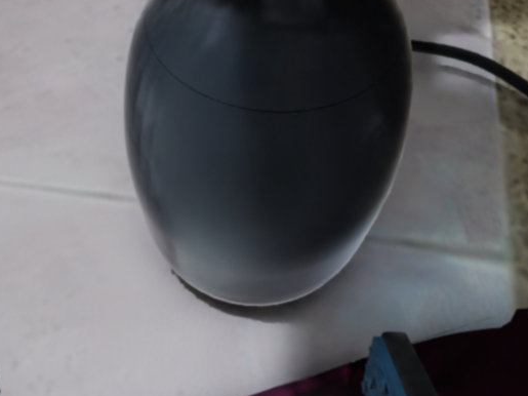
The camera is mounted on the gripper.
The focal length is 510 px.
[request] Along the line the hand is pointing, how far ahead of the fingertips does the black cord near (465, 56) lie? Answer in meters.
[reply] 0.199
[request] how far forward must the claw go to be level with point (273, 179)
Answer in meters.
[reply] 0.059
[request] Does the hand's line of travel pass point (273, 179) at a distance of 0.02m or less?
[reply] no
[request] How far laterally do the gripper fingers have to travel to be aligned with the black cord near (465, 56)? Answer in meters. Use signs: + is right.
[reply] 0.142
